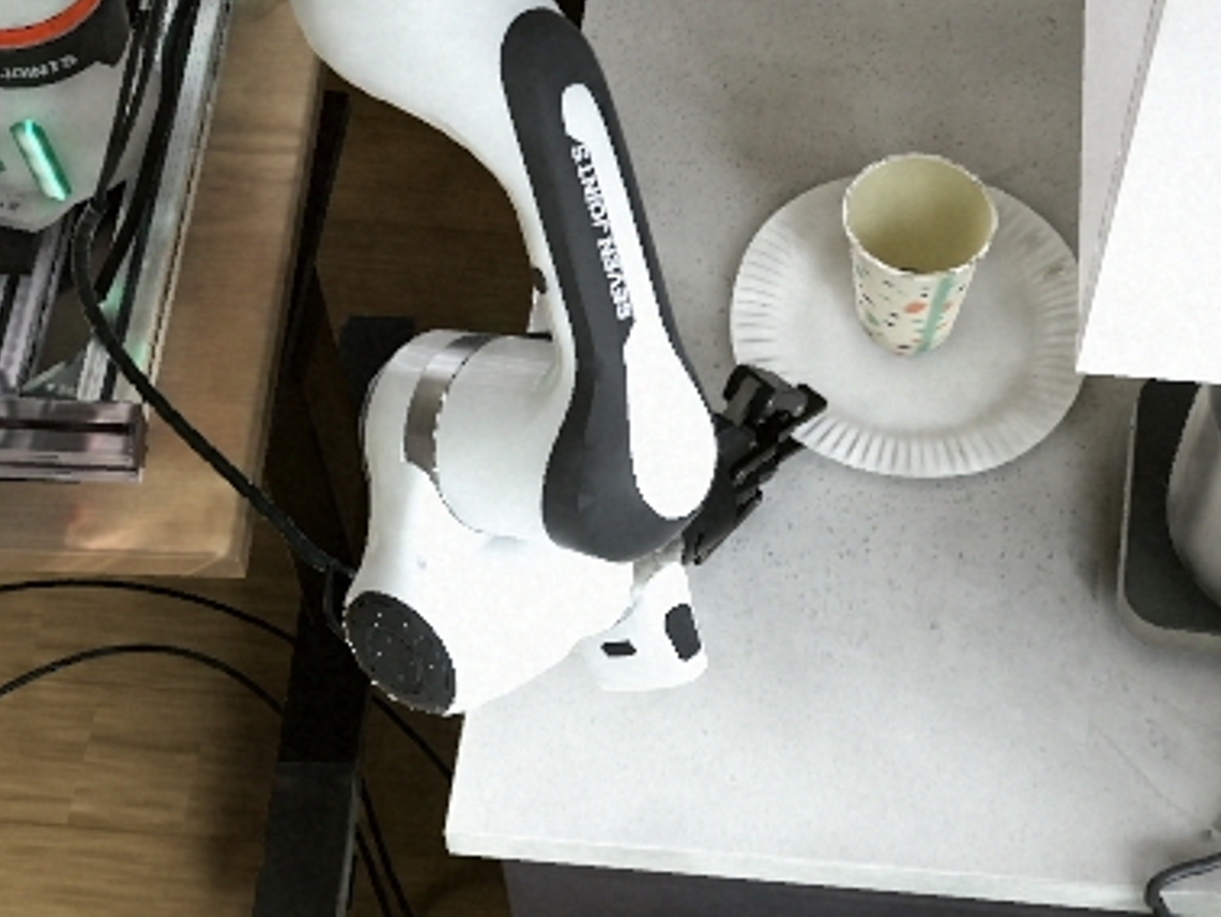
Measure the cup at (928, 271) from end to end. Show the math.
True span ~ 12.0 cm
Endpoints: (909, 155), (940, 342)
Apparent span = sqrt((940 - 909)**2 + (342 - 155)**2) = 190 px
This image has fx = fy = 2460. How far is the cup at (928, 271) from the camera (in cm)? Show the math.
Distance = focal length * true span / apparent span = 2460 * 12.0 / 190 = 155.4 cm
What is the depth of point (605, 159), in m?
1.12
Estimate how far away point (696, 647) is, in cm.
129.6
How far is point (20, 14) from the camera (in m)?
1.49
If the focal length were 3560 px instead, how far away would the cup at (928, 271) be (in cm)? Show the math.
Distance = focal length * true span / apparent span = 3560 * 12.0 / 190 = 224.8 cm
